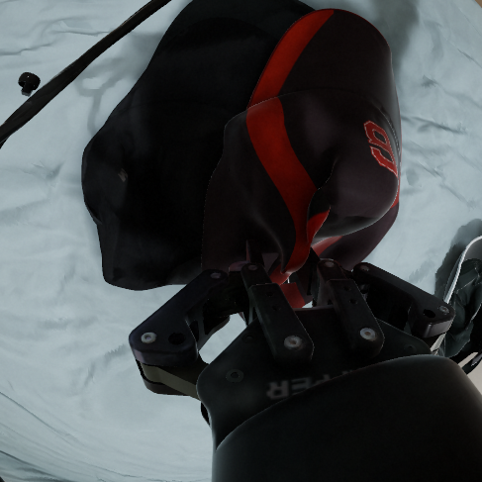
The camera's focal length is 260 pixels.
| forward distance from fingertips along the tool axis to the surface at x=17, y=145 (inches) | 2 |
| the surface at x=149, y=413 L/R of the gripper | left |
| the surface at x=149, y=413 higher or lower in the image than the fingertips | lower |
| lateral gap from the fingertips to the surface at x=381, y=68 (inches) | right by 4 |
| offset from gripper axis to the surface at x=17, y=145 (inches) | left by 10, up by 4 |
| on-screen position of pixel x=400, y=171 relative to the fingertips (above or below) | above |
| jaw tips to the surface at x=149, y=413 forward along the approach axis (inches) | 3 |
